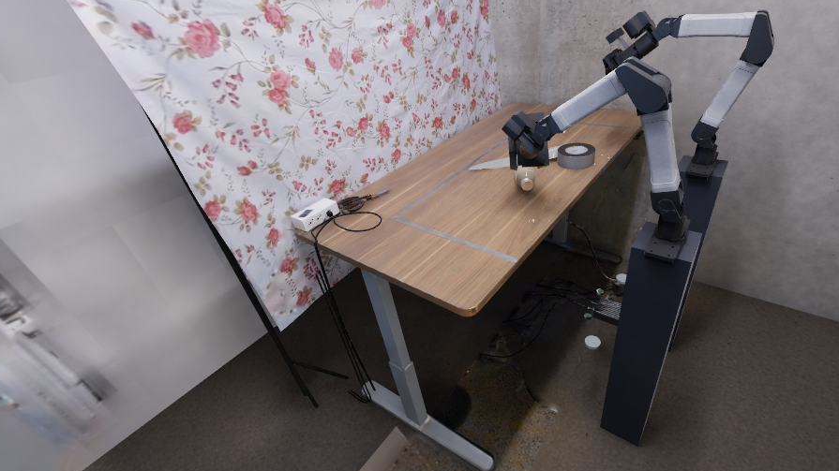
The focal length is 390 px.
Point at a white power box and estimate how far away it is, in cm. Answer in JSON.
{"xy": [307, 214], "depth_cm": 125.4}
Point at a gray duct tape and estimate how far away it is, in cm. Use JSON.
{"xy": [566, 155], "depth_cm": 140.1}
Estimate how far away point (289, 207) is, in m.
1.27
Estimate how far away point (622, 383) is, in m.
1.30
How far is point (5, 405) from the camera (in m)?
1.35
